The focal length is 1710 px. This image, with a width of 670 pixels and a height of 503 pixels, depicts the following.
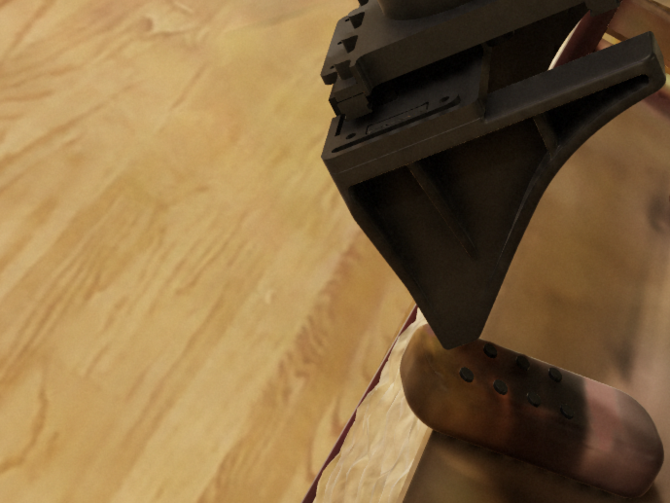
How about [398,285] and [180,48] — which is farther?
[180,48]

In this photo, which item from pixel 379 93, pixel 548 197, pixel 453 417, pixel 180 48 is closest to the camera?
pixel 379 93

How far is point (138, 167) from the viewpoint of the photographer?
1.560 meters

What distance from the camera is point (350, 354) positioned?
4.806ft

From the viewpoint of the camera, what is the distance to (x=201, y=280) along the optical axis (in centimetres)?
145.4

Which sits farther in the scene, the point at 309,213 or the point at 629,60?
the point at 309,213

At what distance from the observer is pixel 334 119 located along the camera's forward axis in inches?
20.44

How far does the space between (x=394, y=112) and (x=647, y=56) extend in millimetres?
80

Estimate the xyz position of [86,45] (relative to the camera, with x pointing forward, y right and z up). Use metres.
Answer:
(1.709, -0.249, 0.206)

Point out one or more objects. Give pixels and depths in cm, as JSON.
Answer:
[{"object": "rounded oblong gadget", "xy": [608, 451], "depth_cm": 58.5}]

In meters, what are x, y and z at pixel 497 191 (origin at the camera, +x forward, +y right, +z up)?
(0.511, 0.049, 0.018)

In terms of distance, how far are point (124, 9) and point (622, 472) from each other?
1313 millimetres

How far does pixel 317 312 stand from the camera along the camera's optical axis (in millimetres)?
1496

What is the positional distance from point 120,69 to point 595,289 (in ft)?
3.437

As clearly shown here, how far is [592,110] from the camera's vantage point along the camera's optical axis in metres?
0.485

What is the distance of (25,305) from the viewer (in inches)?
51.77

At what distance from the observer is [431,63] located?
20.30 inches

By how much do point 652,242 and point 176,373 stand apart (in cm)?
61.5
